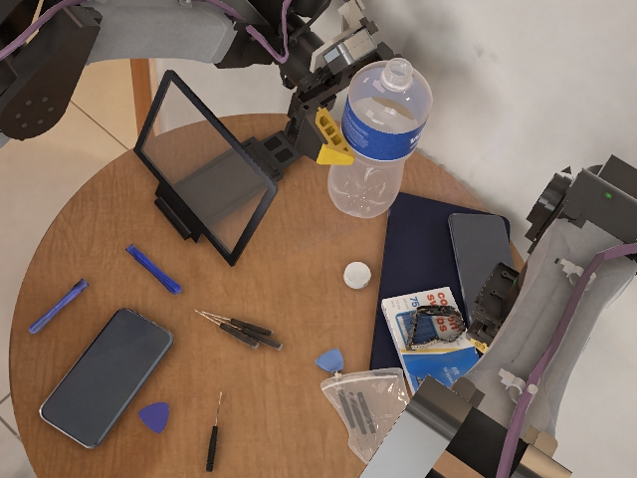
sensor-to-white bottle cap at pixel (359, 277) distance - 36.9 inches
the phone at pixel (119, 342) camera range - 34.1 inches
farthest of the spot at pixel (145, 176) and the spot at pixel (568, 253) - The spot at pixel (145, 176)
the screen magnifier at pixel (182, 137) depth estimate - 35.8 inches
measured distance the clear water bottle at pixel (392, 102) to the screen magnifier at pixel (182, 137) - 9.8 inches
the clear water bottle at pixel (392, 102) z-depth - 31.6 inches
